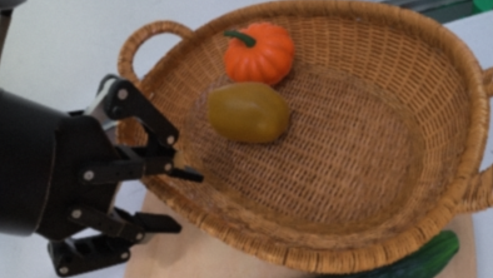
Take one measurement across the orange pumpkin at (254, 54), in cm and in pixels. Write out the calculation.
Actual size: about 8.1 cm
Edge pixels: (225, 54), (294, 54)
Size in pixels = 294 - 225 = 69 px
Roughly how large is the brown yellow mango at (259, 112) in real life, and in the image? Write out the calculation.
Actual size: about 8.3 cm
Edge pixels: (207, 112), (289, 112)
Size in pixels = 289 - 207 = 82 px
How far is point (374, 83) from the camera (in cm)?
26.6
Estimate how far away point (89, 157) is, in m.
0.13
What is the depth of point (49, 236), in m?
0.12
